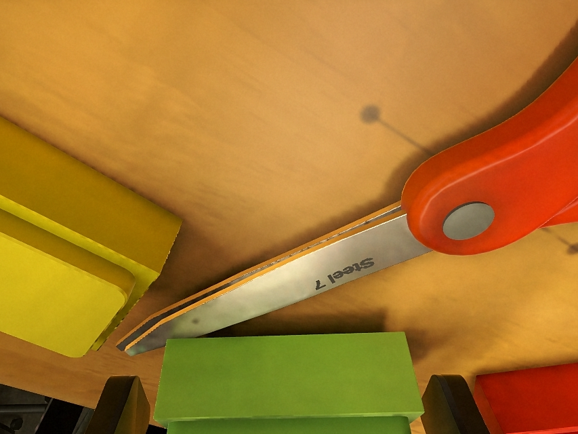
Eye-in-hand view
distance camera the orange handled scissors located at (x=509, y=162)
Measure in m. 0.066 meters
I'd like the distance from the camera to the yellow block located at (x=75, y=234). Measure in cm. 6.4 centimeters
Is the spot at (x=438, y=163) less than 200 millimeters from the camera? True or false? True
